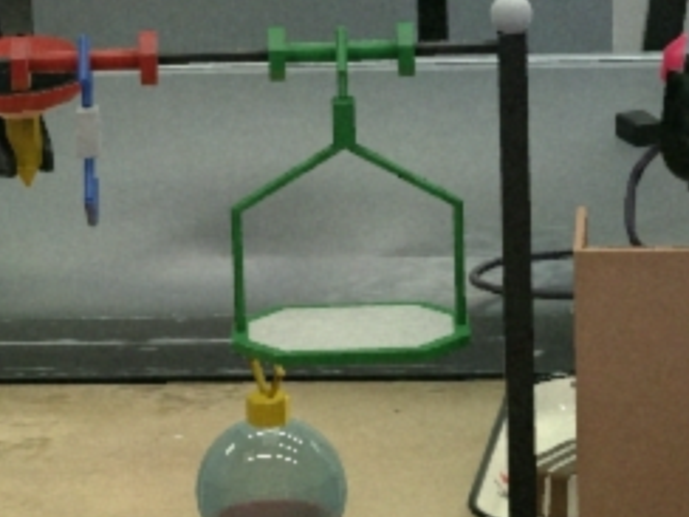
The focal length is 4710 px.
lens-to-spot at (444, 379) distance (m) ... 2.74
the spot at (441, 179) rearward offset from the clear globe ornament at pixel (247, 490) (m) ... 0.73
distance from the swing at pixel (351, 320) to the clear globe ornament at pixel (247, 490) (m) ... 0.15
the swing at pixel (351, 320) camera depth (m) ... 2.32
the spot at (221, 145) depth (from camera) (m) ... 3.26
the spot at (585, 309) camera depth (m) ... 2.02
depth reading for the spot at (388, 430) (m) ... 2.66
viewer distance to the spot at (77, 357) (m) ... 2.80
